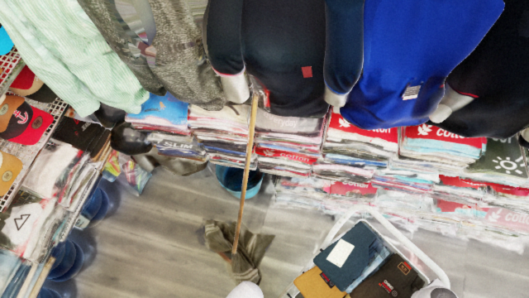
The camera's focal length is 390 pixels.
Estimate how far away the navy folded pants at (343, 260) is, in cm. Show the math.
Actual size ≈ 27.0 cm
Endpoints: (327, 276), (372, 233)
Apparent size = √((372 − 327)² + (276 − 233)²) = 62 px
Depth = focal length × actual size / apparent size = 390 × 27.0 / 62 = 169.8 cm
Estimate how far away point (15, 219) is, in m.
1.725
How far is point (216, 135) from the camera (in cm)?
179.3
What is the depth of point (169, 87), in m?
1.405
